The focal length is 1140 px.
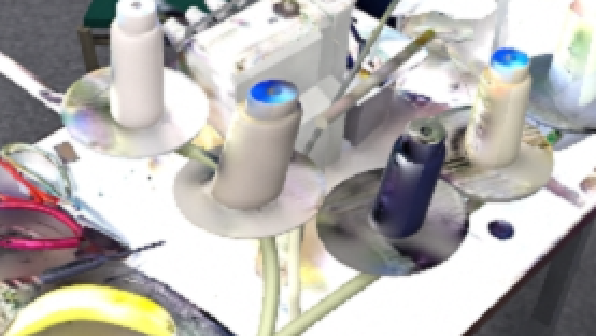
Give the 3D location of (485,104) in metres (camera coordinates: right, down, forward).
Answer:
(0.175, -0.059, 1.055)

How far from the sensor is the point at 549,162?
110.3cm

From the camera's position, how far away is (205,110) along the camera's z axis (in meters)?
1.050

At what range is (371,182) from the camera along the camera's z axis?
1068mm

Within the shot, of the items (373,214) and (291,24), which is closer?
(373,214)

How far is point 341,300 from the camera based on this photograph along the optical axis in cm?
96.9

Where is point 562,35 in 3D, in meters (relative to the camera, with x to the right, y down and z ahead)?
(0.270, -0.135, 1.150)

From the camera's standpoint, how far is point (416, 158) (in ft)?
3.125

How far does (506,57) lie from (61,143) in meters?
0.622

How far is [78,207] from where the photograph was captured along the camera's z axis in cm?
133.1

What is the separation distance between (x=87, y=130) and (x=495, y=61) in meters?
0.375

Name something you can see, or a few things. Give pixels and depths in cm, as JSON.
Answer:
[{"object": "black thread cone", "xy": [394, 218], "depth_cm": 99.1}]

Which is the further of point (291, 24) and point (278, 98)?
point (291, 24)

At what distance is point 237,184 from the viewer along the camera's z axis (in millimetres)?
945

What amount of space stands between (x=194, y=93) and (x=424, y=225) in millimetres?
248

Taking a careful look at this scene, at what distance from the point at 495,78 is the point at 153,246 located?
45.6cm

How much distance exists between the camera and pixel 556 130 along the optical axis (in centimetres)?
118.9

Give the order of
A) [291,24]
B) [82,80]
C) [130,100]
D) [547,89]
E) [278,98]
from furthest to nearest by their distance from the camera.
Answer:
[291,24] → [547,89] → [82,80] → [130,100] → [278,98]
